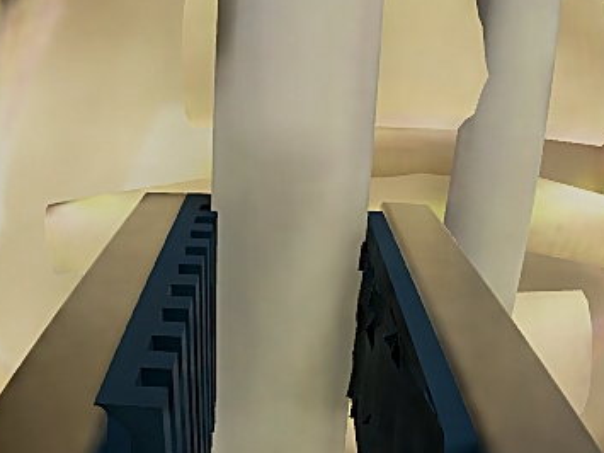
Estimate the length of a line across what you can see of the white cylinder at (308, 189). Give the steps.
Real size ≈ 1.6 cm
Edges: (211, 184), (368, 193)
Size in the image = √((368 - 211)² + (193 - 184)²) = 157 px
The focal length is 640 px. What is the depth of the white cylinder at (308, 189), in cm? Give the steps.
Distance from the camera = focal length · real size / size in the image = 640 · 1.6 / 157 = 6.5 cm
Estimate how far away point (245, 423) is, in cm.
7.2
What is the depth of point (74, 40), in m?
0.127
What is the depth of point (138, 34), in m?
0.128
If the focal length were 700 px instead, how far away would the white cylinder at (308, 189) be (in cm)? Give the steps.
Distance from the camera = focal length · real size / size in the image = 700 · 1.6 / 157 = 7.1 cm
